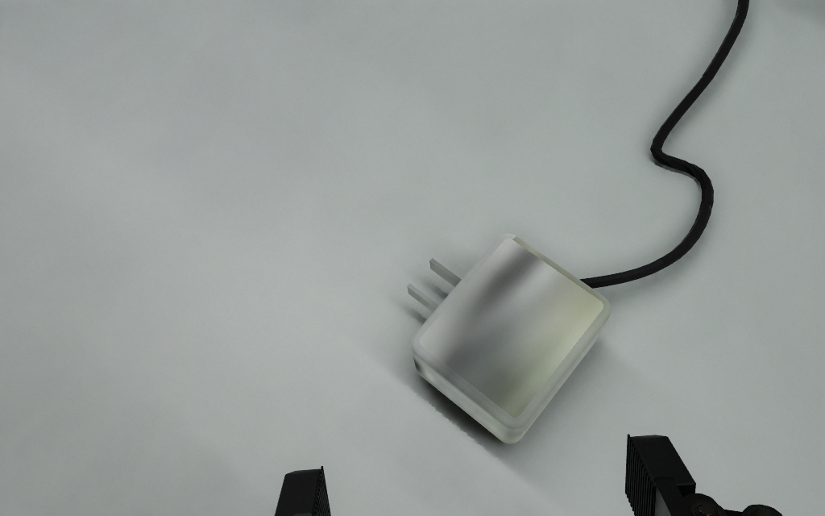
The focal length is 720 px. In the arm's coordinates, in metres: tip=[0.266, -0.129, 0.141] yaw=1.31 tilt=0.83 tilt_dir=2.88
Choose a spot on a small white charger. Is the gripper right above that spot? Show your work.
Small white charger: pixel (503, 314)
Spot straight below the gripper: (471, 505)
Gap right in the picture: about 0.016 m
Gap up in the picture: about 0.055 m
Picture right, in the arm's axes = (cos(yaw), sin(yaw)) = (cos(1.31), sin(1.31)) = (0.258, 0.966)
Picture up, in the arm's axes = (-sin(yaw), cos(yaw)) = (-0.966, 0.258)
Move = gap right * picture right + gap up * picture up = 0.016 * (0.258, 0.966) + 0.055 * (-0.966, 0.258) = (-0.049, 0.030) m
New position = tip + move = (0.266, -0.129) + (-0.049, 0.030) = (0.217, -0.099) m
Distance to move = sqrt((-0.049)^2 + 0.030^2) = 0.057 m
Lined up (within 0.02 m)? 0.057 >= 0.02, so no
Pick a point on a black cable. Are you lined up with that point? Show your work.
Black cable: pixel (743, 10)
Spot straight below the gripper: (471, 505)
Gap right in the picture: about 0.136 m
Gap up in the picture: about 0.187 m
Picture right, in the arm's axes = (cos(yaw), sin(yaw)) = (cos(1.31), sin(1.31)) = (0.258, 0.966)
Picture up, in the arm's axes = (-sin(yaw), cos(yaw)) = (-0.966, 0.258)
Move = gap right * picture right + gap up * picture up = 0.136 * (0.258, 0.966) + 0.187 * (-0.966, 0.258) = (-0.146, 0.180) m
New position = tip + move = (0.266, -0.129) + (-0.146, 0.180) = (0.120, 0.051) m
Distance to move = sqrt((-0.146)^2 + 0.180^2) = 0.232 m
Lined up (within 0.02 m)? 0.232 >= 0.02, so no
